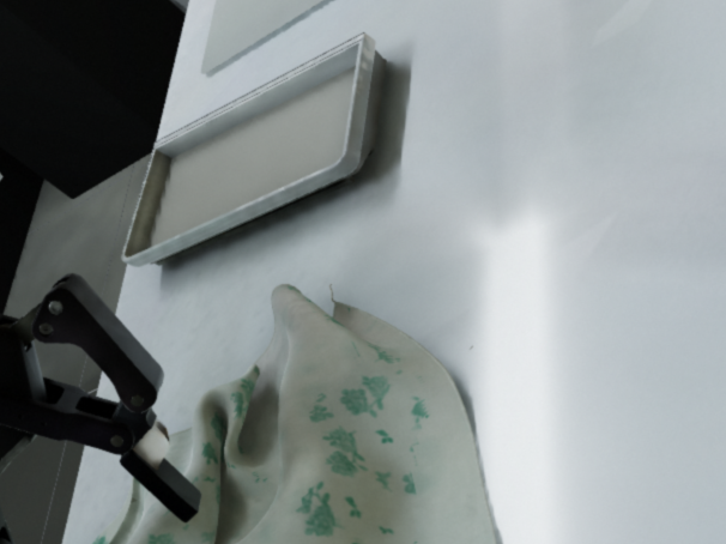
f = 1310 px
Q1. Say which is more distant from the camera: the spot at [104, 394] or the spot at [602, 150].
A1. spot at [104, 394]

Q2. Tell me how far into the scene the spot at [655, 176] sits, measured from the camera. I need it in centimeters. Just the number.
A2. 54.6

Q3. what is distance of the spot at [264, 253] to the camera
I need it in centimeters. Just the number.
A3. 71.1

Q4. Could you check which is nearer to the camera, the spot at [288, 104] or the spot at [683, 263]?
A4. spot at [683, 263]

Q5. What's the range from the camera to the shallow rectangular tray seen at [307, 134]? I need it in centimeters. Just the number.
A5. 72.3

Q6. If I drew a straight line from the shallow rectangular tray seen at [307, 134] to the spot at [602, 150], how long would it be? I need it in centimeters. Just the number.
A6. 20.1

